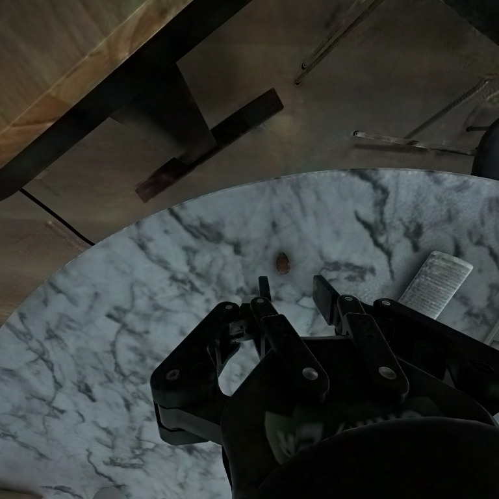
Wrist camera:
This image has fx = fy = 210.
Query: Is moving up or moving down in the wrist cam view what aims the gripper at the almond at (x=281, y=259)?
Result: For the jaws to point directly at the almond at (x=281, y=259), the camera frame direction is up.
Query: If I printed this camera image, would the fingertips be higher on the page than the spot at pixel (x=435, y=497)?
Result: Yes.
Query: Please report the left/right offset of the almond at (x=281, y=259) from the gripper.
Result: The lateral offset of the almond at (x=281, y=259) from the gripper fingertips is 0.004 m to the left.
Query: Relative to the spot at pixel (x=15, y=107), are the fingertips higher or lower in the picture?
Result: In the picture, the fingertips appear lower than the spot at pixel (x=15, y=107).
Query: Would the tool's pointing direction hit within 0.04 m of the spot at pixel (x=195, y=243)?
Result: no
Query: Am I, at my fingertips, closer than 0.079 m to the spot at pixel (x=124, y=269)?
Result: no
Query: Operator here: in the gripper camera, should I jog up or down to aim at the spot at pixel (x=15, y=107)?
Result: For the jaws to point directly at the spot at pixel (x=15, y=107), the camera frame direction is up.
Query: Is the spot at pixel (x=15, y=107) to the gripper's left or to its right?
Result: Compared with the jaws, the spot at pixel (x=15, y=107) is off to the left.
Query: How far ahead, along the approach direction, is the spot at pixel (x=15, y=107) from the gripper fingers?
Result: Counting only the direction the gripper points, the spot at pixel (x=15, y=107) is ahead of the jaw tips by 0.061 m.
